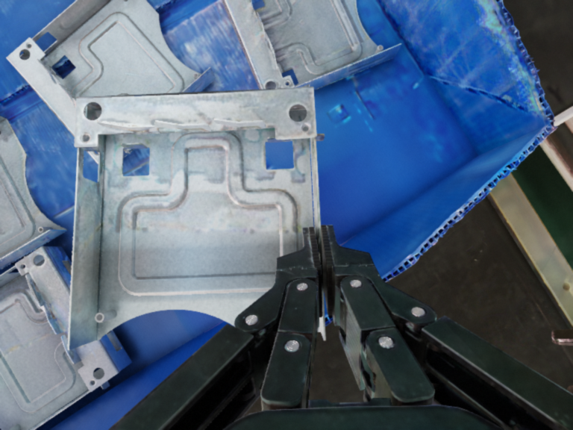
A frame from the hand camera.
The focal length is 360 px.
Now determine: pixel <248, 32> or the silver metal accessory at <148, 242>, which is farther from the camera? pixel <248, 32>
I want to know how far pixel <561, 385> is from the camera. Looks like 466 mm.
whether pixel <101, 390> is farther from the viewer than pixel <291, 231>
(yes/no) Yes
Say how far the silver metal accessory at <148, 242> is from pixel <291, 231>. Approximately 71 mm.
Depth reading at pixel <148, 85>? It's 294 mm away.
Which has more distance from the camera: pixel <478, 120> or pixel <258, 160>? Pixel <478, 120> lies farther out.
How far apart, point to point, are pixel <561, 385> and pixel <101, 390>? Estimated: 544 mm.
Based on this photo, what's the distance between pixel <258, 160> and pixel <478, 120>? I'd say 185 mm.
